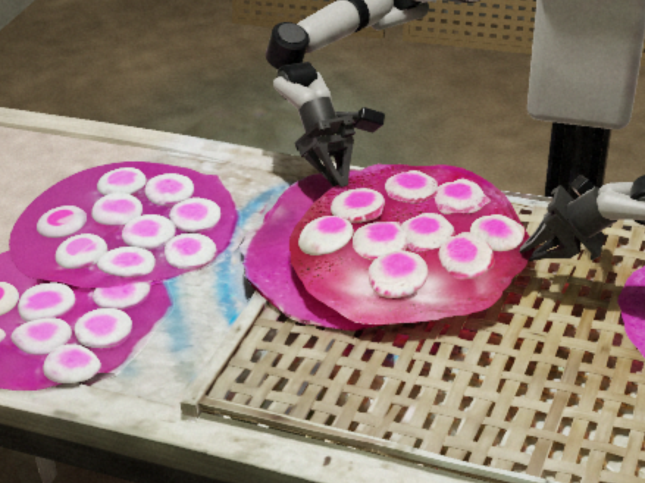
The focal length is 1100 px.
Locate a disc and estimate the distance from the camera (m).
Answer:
(53,367), 1.528 m

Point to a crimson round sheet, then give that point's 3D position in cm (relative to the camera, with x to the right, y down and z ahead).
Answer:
[351, 292], at (4.2, 7.4, 159.2)

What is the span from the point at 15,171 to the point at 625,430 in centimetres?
115.9

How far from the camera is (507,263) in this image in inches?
63.77

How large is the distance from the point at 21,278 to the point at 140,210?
0.232m

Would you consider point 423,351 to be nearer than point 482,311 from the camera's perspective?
Yes

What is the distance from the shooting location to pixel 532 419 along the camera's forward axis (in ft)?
4.732

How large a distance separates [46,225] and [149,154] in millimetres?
273

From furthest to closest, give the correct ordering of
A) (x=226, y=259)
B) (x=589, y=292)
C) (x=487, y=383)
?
(x=226, y=259) > (x=589, y=292) > (x=487, y=383)

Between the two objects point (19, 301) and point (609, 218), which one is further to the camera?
point (19, 301)

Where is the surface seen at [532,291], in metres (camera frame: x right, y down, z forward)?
(0.311, 0.074, 1.645)

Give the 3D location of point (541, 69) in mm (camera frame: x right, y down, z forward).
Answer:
(356, -279, 1816)

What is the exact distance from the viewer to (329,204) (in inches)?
68.41

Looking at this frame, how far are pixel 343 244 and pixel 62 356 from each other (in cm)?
44.0

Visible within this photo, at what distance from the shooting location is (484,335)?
61.71 inches

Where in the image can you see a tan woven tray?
[257,325]

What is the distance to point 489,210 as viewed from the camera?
1706mm

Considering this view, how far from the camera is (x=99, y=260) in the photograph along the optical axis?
1734 mm

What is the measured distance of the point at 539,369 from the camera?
151.2 centimetres

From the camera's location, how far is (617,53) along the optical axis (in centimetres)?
176.0
